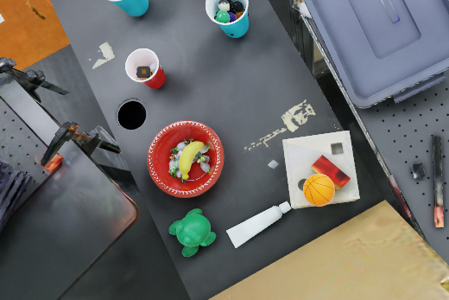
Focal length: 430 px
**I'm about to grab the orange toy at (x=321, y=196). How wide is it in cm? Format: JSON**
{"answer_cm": 6}

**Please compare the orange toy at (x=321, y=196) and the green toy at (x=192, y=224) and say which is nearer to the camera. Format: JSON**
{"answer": "orange toy"}

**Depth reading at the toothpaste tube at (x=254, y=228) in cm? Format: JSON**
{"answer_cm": 98}

